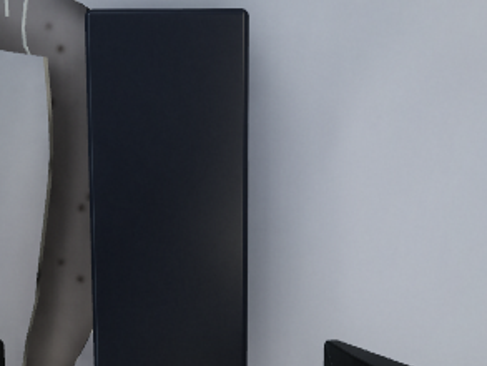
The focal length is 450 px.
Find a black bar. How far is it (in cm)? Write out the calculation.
Location: (153, 353)
Edges: (89, 219), (247, 219)
Apparent size = 247 - 89 = 158 px
Physical size ~ 3.4 cm
Depth = focal length * physical size / apparent size = 450 * 3.4 / 158 = 9.7 cm
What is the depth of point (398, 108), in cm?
12.0
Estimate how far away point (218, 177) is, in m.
0.095
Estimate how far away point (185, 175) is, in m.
0.095
